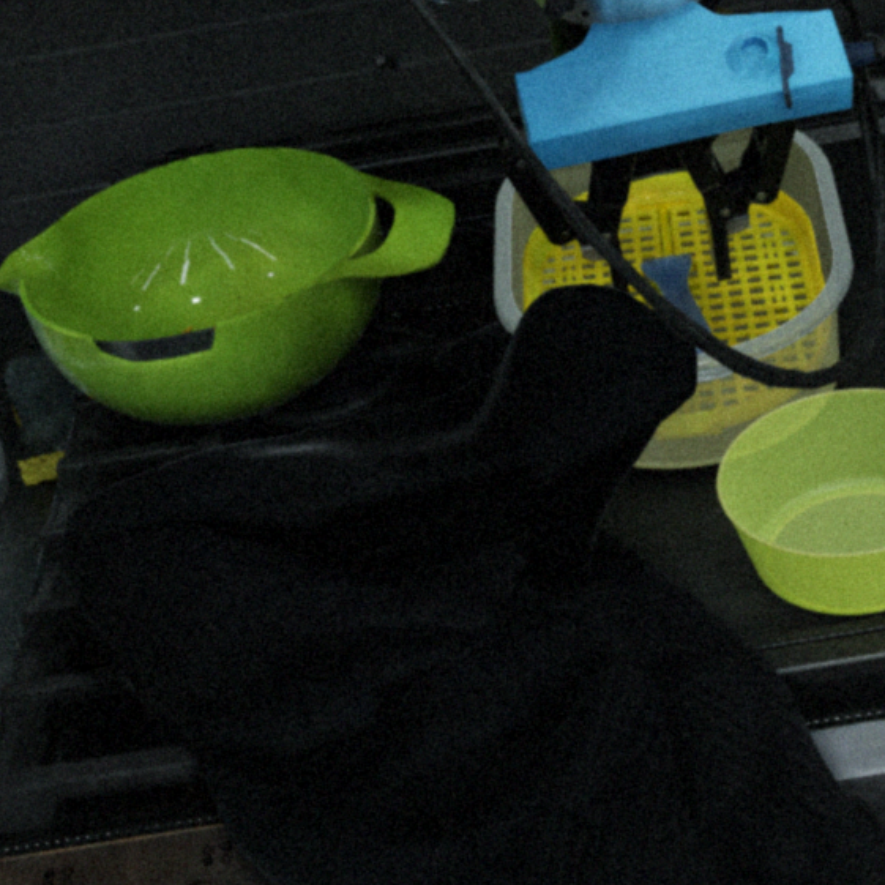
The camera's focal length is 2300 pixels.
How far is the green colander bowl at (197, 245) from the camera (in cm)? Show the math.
True span ≈ 19.0 cm
Opposite edges: (72, 384), (363, 173)
Apparent span = √((363 - 72)² + (384 - 173)²) = 359 px
Depth = focal length × true span / apparent span = 2300 × 19.0 / 359 = 121.7 cm
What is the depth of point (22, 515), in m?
1.344
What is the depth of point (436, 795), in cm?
95.2
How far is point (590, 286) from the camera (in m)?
1.020
